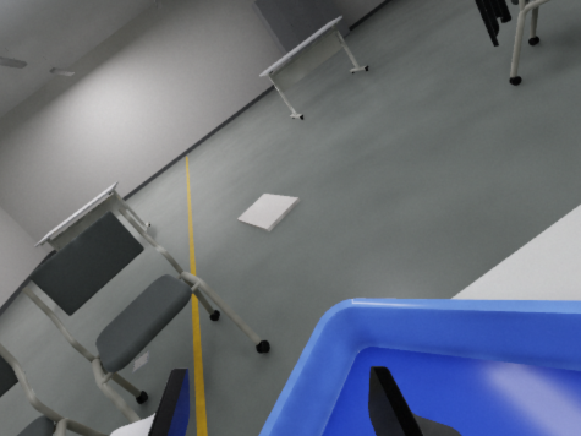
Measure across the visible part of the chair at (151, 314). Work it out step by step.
True size: about 59.5 cm
Edges: (91, 364), (198, 276)
Size in pixels = sqrt((198 - 91)^2 + (364 - 276)^2) = 139 px
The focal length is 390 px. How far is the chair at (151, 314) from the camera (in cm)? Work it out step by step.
Depth = focal length * true size / size in pixels = 390 * 59.5 / 139 = 166.9 cm
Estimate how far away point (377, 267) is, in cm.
175.5
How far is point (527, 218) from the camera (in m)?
1.455
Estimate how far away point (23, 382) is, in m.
1.469
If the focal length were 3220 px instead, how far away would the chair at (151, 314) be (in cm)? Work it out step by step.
Depth = focal length * true size / size in pixels = 3220 * 59.5 / 139 = 1378.3 cm
